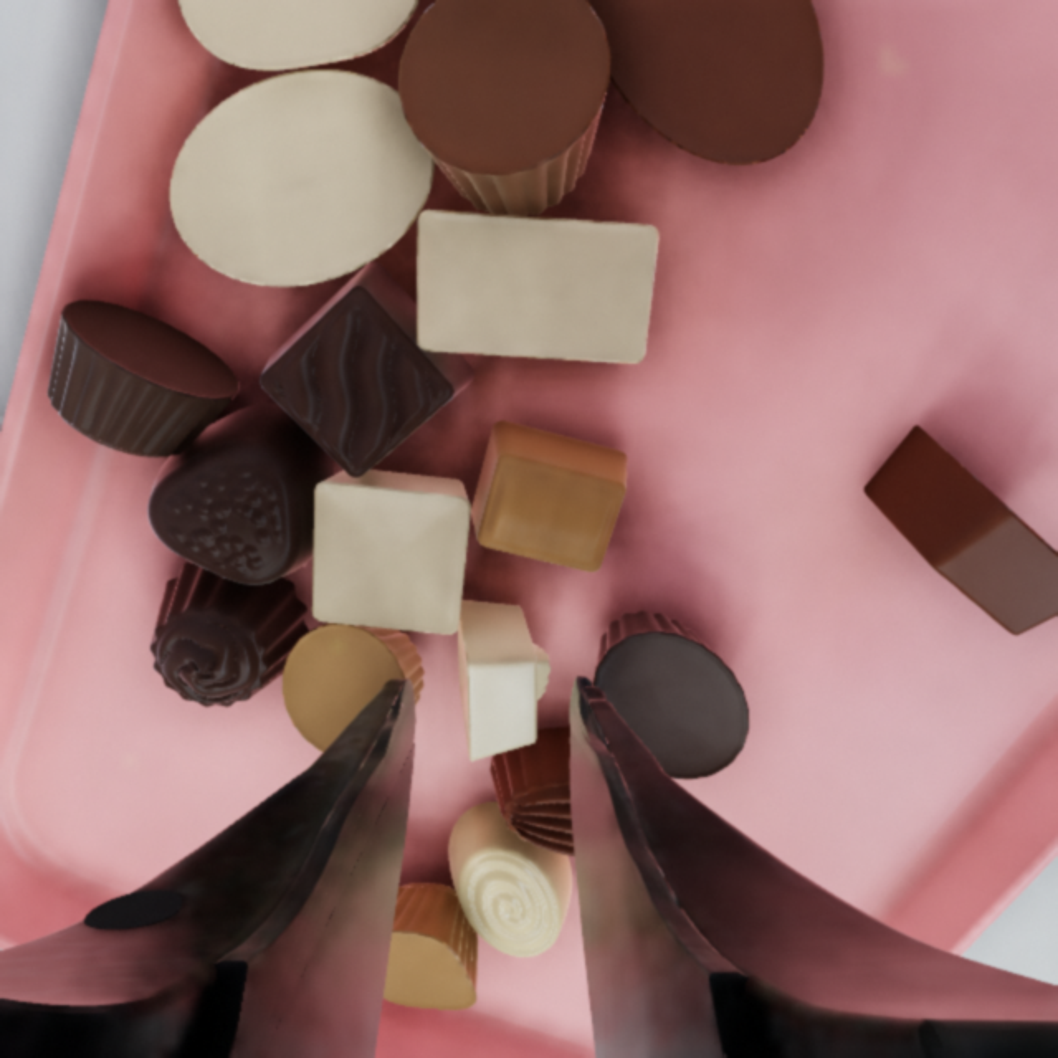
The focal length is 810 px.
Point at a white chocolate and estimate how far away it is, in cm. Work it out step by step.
Position in the image: (490, 645)
Opposite edges: (501, 603), (508, 750)
Apparent size = √((508 - 501)² + (750 - 603)²) = 147 px
Actual size ≈ 2.9 cm
Depth = focal length × actual size / apparent size = 810 × 2.9 / 147 = 16.0 cm
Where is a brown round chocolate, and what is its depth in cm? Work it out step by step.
Position in the image: (513, 106)
Opposite edges: (402, 108), (601, 108)
Apparent size = 601 - 402 = 199 px
Actual size ≈ 2.7 cm
Depth = focal length × actual size / apparent size = 810 × 2.7 / 199 = 11.0 cm
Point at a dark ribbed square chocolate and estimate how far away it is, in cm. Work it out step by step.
Position in the image: (344, 359)
Opposite edges: (313, 315), (414, 431)
Apparent size = √((414 - 313)² + (431 - 315)²) = 154 px
Actual size ≈ 2.4 cm
Depth = focal length × actual size / apparent size = 810 × 2.4 / 154 = 12.6 cm
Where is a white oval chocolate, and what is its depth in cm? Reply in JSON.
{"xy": [273, 192], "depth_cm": 12.2}
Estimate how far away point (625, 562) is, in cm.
15.9
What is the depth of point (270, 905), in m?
0.069
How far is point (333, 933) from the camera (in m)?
0.083
